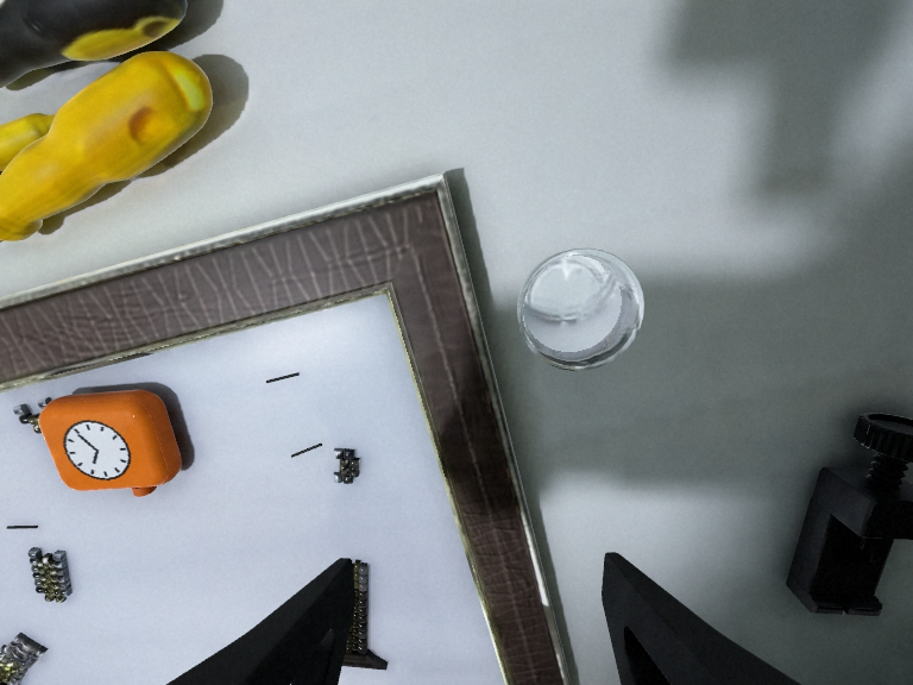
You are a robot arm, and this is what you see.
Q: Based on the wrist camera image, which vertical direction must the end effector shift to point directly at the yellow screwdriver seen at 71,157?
up
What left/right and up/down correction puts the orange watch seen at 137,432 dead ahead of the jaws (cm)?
11.3 left; 1.9 up
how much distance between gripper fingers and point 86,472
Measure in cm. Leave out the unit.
13.9
